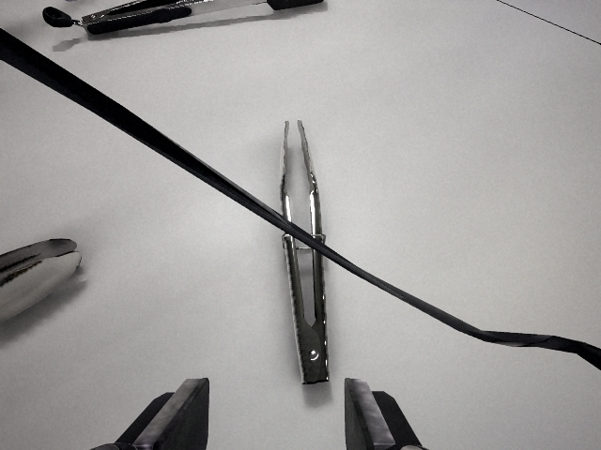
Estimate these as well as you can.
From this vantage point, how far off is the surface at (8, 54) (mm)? 23
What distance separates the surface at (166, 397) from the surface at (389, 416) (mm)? 62
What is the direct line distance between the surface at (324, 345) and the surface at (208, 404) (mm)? 92
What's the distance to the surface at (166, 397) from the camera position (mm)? 96
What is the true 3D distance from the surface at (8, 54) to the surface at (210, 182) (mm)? 17
